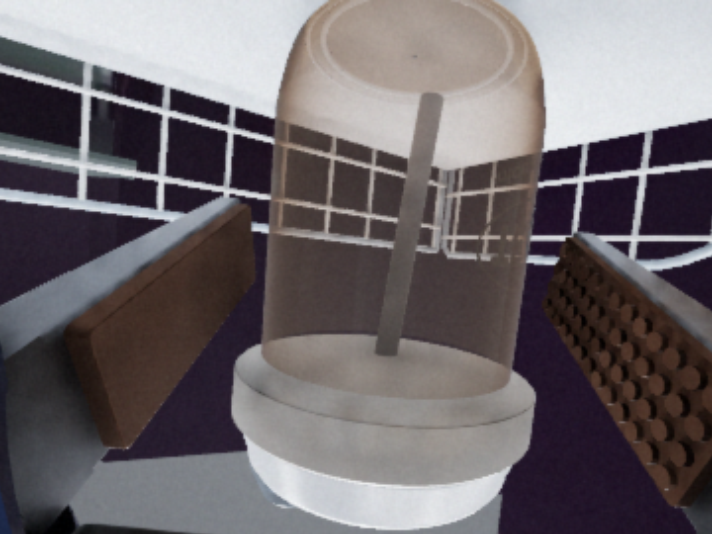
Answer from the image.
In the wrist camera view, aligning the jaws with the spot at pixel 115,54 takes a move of ninety-five millimetres to the left and forty-seven millimetres up.
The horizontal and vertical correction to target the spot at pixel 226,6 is forty-five millimetres to the left and fifty-five millimetres up.
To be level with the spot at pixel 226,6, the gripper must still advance fifteen millimetres.
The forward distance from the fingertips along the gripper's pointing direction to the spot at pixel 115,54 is forty-two millimetres.
